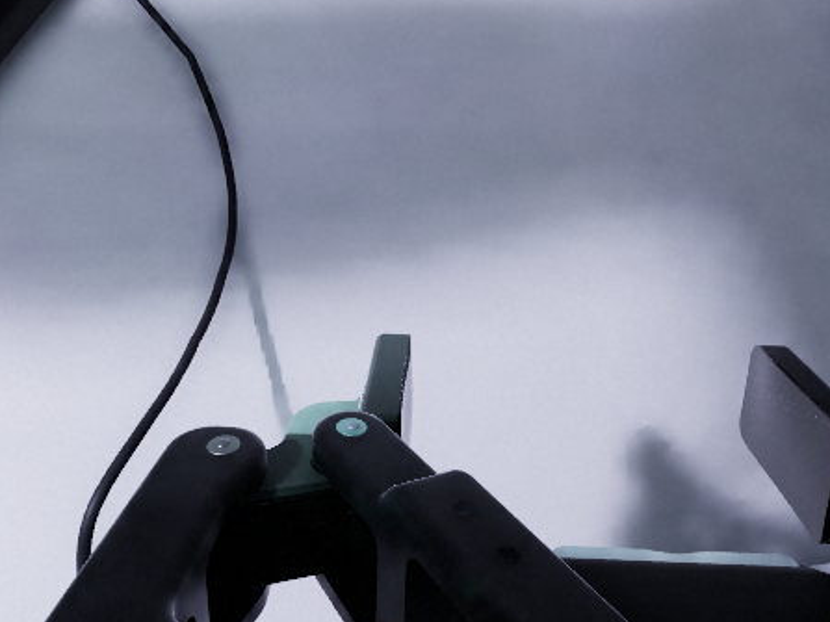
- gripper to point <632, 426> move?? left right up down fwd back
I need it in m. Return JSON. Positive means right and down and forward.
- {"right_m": 0.05, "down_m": 0.10, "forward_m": 0.14}
